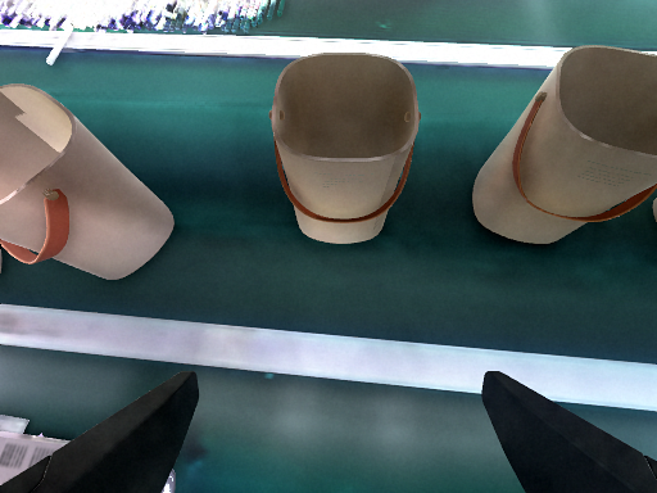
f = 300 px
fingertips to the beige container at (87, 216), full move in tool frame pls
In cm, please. left 19.6 centimeters, then up 2.6 centimeters, then forward 15.9 centimeters
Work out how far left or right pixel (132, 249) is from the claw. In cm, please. left 19.8 centimeters
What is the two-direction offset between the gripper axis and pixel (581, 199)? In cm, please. right 20.3 centimeters, then up 3.9 centimeters
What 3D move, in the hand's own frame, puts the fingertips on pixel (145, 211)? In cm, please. left 18.1 centimeters, then up 2.3 centimeters, then forward 21.0 centimeters
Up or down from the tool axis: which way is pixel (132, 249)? down
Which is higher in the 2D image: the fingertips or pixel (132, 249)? pixel (132, 249)
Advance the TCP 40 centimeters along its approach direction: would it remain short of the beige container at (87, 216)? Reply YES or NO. NO
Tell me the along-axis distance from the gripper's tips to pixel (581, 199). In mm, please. about 167 millimeters
